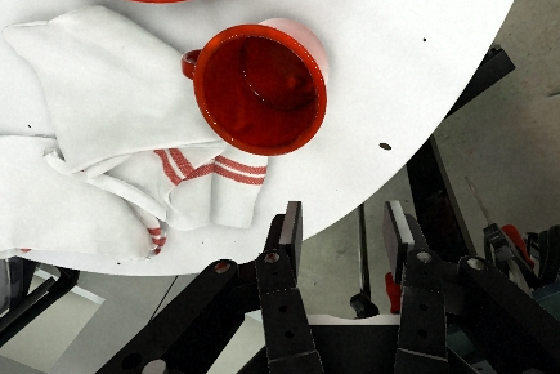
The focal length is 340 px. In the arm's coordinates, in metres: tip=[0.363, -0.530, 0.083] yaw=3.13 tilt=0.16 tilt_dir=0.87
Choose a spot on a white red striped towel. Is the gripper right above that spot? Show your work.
White red striped towel: pixel (94, 88)
Going straight down, the gripper lands at: (354, 102)
Gap right in the picture ~ -0.239 m
Gap up in the picture ~ 0.011 m
Picture right, in the arm's axes = (cos(yaw), sin(yaw)) = (cos(3.13), sin(3.13)) = (-1.000, 0.012)
Picture up, in the arm's axes = (-sin(yaw), cos(yaw)) = (-0.012, -1.000)
Move = gap right * picture right + gap up * picture up = -0.239 * (-1.000, 0.012) + 0.011 * (-0.012, -1.000) = (0.239, -0.014) m
Goal = tip + move = (0.363, -0.530) + (0.239, -0.014) = (0.602, -0.544) m
Distance to move = sqrt(0.239**2 + (-0.014)**2) = 0.239 m
Lined up (within 0.02 m)? 0.239 >= 0.02, so no
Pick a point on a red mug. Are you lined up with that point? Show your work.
Red mug: pixel (251, 96)
Going straight down, the gripper lands at: (354, 102)
Gap right in the picture ~ -0.092 m
Gap up in the picture ~ 0.007 m
Picture right, in the arm's axes = (cos(yaw), sin(yaw)) = (cos(3.13), sin(3.13)) = (-1.000, 0.012)
Picture up, in the arm's axes = (-sin(yaw), cos(yaw)) = (-0.012, -1.000)
Move = gap right * picture right + gap up * picture up = -0.092 * (-1.000, 0.012) + 0.007 * (-0.012, -1.000) = (0.092, -0.008) m
Goal = tip + move = (0.363, -0.530) + (0.092, -0.008) = (0.455, -0.538) m
Distance to move = sqrt(0.092**2 + (-0.008)**2) = 0.092 m
Lined up (within 0.02 m)? 0.092 >= 0.02, so no
